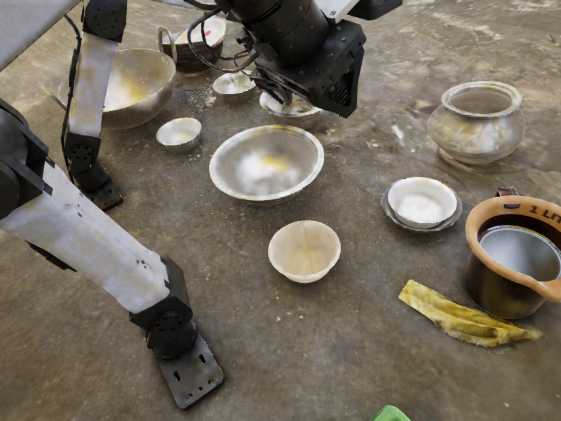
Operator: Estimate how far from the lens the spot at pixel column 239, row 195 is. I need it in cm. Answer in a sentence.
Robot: The spot at pixel column 239, row 195 sits 65.9 centimeters from the camera.
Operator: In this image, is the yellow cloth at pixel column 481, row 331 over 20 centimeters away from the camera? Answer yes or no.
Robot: Yes
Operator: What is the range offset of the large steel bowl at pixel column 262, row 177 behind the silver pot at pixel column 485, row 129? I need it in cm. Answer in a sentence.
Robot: From the camera, the large steel bowl at pixel column 262, row 177 is more distant than the silver pot at pixel column 485, row 129 by 13.0 centimeters.
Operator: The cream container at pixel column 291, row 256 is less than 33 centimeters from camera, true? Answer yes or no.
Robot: No
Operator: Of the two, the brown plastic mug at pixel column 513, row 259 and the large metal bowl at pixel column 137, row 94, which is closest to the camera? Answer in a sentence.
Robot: Between the brown plastic mug at pixel column 513, row 259 and the large metal bowl at pixel column 137, row 94, the one closer to the camera is the brown plastic mug.
